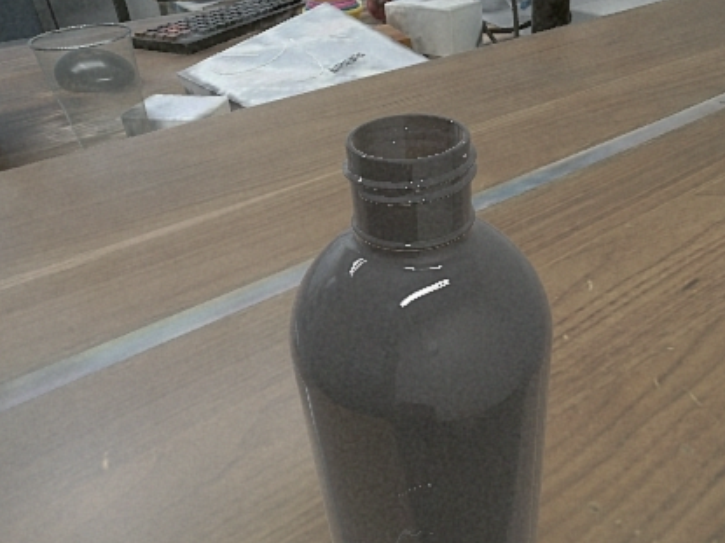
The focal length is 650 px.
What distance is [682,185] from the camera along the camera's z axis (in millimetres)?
386

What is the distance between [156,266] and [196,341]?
0.08 meters

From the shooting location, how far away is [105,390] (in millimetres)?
288

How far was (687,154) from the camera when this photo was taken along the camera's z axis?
0.42m

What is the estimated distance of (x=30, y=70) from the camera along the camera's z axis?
38.46 inches

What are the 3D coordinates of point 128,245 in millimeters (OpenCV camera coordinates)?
(-133, -15, 393)

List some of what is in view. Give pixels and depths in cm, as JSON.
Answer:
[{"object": "clear cup", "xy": [62, 67], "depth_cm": 58.7}, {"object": "grey bottle", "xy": [393, 355], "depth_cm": 12.5}, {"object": "keyboard", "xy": [266, 13], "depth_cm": 110.1}]

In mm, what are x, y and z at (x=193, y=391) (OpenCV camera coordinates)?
(-70, 51, 280)

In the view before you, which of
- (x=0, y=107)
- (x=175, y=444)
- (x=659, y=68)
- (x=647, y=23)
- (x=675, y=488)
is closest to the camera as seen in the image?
(x=675, y=488)

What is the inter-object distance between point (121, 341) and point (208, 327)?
0.04 meters

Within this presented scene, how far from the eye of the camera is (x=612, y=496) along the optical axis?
0.691ft

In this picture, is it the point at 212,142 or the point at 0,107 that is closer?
the point at 212,142

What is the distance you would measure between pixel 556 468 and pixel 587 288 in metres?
0.11

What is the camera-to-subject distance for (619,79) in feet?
1.83

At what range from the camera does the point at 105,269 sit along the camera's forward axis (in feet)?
1.22

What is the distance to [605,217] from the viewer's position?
0.36m

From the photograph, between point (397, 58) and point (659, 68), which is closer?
point (659, 68)

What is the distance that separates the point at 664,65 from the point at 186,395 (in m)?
0.53
